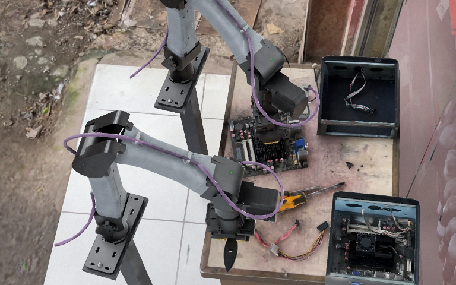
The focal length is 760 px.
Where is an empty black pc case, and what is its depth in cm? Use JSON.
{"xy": [357, 104], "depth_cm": 187.8}
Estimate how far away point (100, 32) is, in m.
2.971
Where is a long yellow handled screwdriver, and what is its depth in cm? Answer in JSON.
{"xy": [295, 200], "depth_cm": 174.7}
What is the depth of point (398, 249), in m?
1.683
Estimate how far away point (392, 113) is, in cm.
187.9
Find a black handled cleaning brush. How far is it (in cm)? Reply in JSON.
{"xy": [229, 257], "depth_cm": 159.9}
